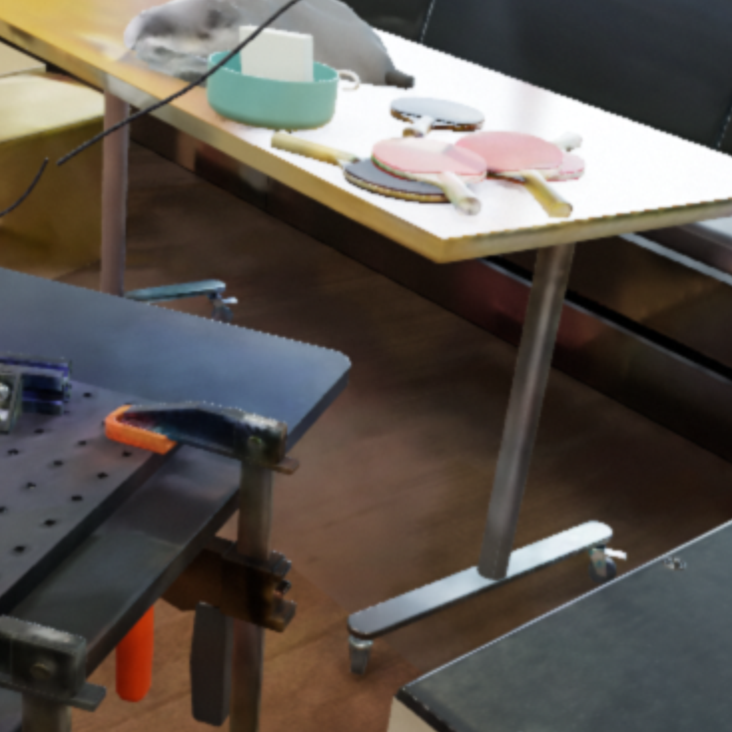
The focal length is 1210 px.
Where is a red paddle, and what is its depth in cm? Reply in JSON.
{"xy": [409, 160], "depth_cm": 146.1}
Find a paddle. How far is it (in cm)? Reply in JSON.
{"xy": [423, 122], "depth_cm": 168.9}
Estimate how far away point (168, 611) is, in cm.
188.3
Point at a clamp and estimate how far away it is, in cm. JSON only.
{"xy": [230, 575], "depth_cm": 67.7}
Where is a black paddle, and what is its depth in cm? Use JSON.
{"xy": [375, 184], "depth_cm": 140.2}
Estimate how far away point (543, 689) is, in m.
0.504
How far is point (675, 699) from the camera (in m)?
0.512
